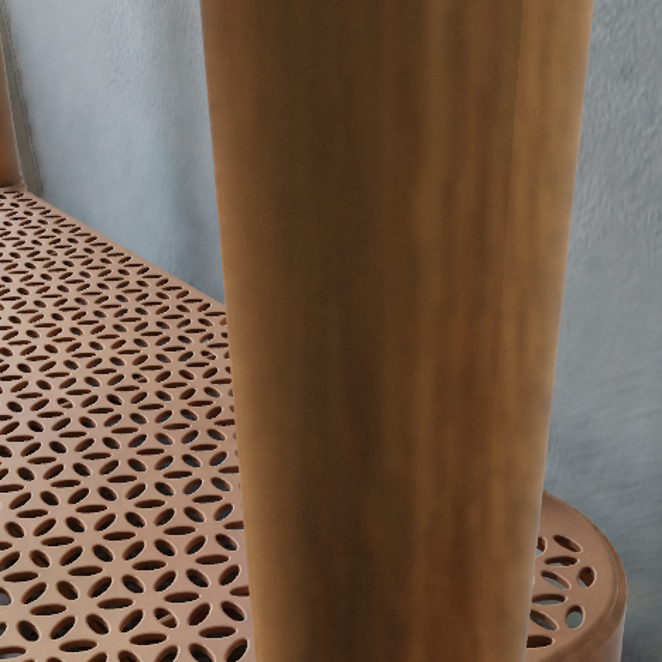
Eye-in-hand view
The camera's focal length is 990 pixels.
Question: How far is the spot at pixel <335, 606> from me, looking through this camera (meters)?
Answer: Approximately 0.115 m.

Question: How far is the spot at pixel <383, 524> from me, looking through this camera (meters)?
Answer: Approximately 0.108 m.

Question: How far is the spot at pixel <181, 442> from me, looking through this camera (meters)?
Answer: Approximately 0.511 m.

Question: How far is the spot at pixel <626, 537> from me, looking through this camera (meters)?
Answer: Approximately 0.520 m.

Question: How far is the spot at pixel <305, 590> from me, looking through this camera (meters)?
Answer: Approximately 0.116 m.

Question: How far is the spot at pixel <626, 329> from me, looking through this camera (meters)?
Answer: Approximately 0.493 m.

